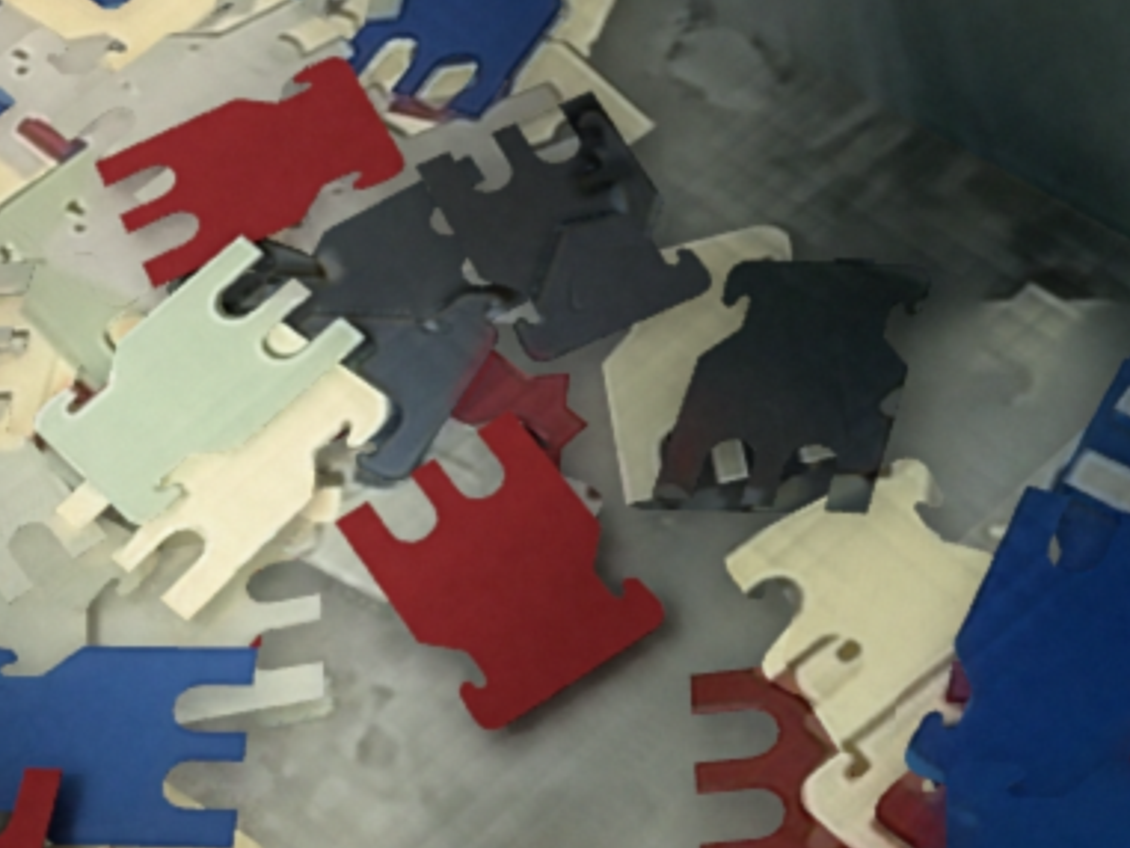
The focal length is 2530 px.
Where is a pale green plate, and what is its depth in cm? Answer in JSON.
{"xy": [164, 386], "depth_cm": 69.0}
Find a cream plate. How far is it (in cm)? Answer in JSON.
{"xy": [238, 511], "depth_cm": 66.5}
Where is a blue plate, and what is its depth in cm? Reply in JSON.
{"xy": [1101, 656], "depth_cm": 56.6}
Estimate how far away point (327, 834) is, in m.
0.62
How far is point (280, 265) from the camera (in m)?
0.71
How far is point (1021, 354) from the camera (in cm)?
63.3
